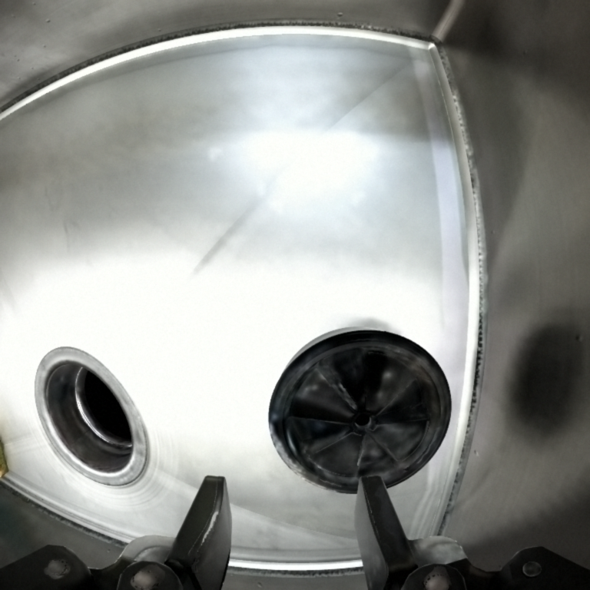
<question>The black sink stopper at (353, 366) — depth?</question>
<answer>about 13.4 centimeters</answer>
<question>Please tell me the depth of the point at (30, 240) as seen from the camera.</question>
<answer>about 15.0 centimeters</answer>
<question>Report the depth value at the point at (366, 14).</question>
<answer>about 12.1 centimeters</answer>
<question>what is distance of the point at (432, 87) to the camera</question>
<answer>about 14.2 centimeters</answer>
